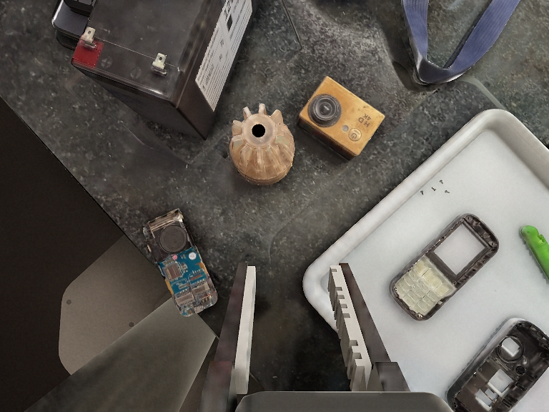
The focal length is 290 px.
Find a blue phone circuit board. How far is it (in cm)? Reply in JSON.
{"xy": [198, 287], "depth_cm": 25.9}
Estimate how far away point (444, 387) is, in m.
0.260
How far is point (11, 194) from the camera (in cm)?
115.6
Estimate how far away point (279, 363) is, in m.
0.263
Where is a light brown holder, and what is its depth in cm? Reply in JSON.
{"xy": [254, 154], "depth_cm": 20.4}
